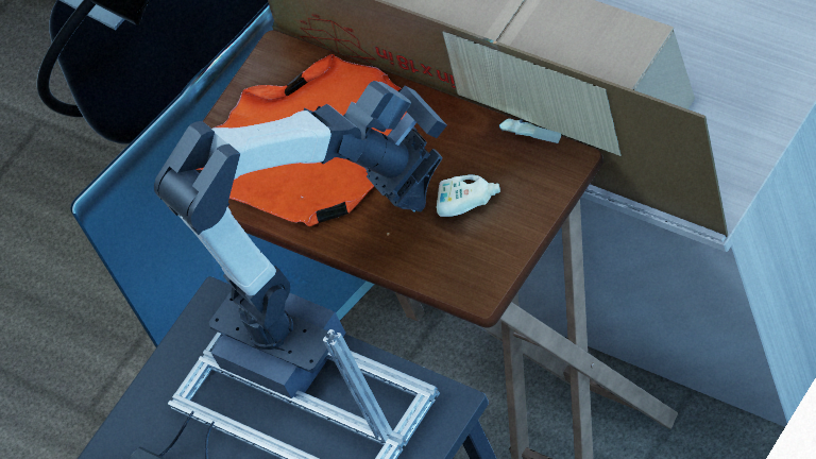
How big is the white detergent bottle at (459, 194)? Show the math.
Physical span ≈ 9.7 cm
Edge pixels: (436, 200), (499, 185)
Span in pixels = sqrt((499 - 436)^2 + (200 - 185)^2) = 65 px
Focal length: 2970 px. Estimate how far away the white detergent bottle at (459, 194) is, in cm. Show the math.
Distance = focal length * physical span / span in pixels = 2970 * 9.7 / 65 = 443.2 cm
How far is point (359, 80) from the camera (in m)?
4.676
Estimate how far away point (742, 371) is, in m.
4.861
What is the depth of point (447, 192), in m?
4.470
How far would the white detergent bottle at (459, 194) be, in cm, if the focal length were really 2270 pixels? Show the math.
Distance = focal length * physical span / span in pixels = 2270 * 9.7 / 65 = 338.8 cm
